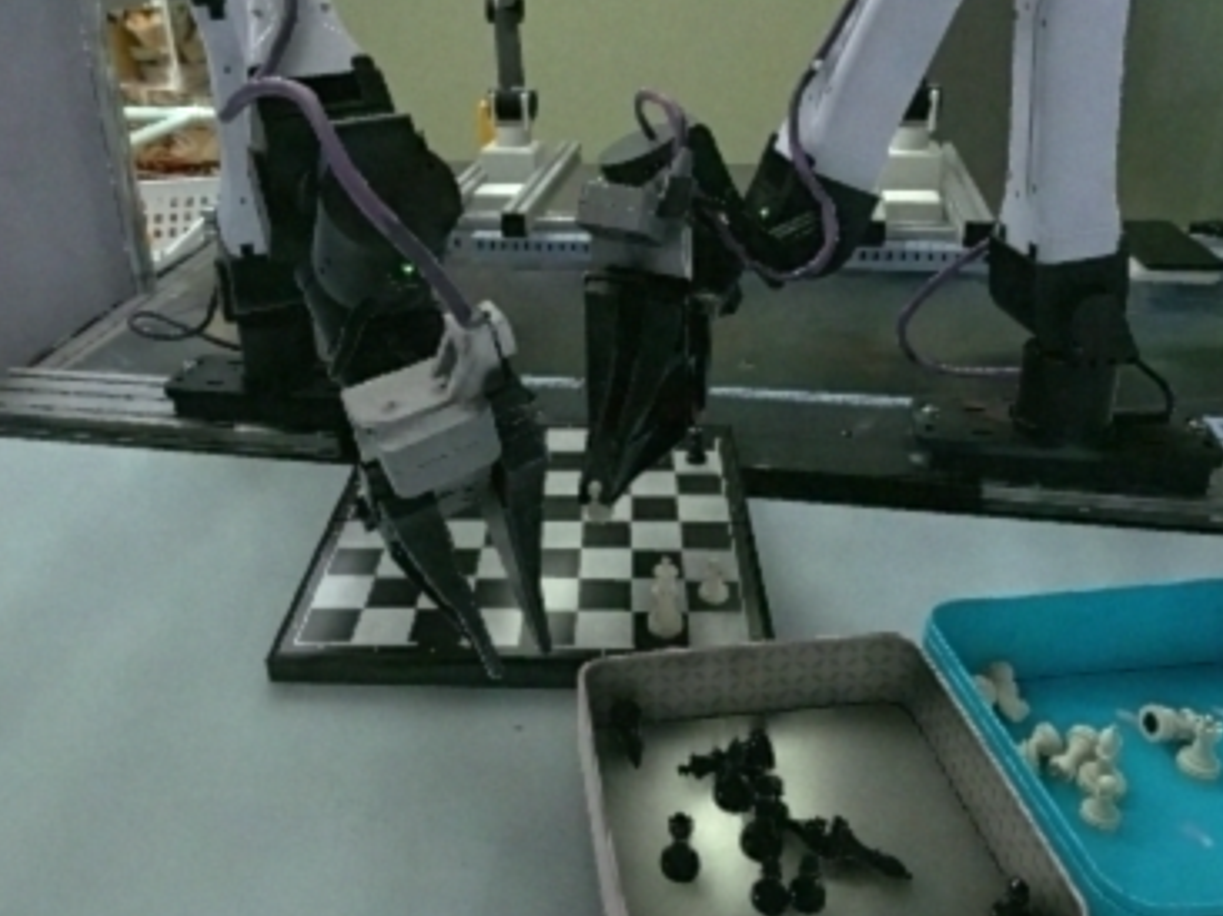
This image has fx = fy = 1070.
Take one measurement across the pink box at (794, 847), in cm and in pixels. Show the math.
True size ≈ 18.3 cm
Edges: (598, 868), (1035, 822)
Size in the image = sqrt((1035 - 598)^2 + (868 - 822)^2) = 439 px
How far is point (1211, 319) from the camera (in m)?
1.009
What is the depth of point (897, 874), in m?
0.454
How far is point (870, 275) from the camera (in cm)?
116.4
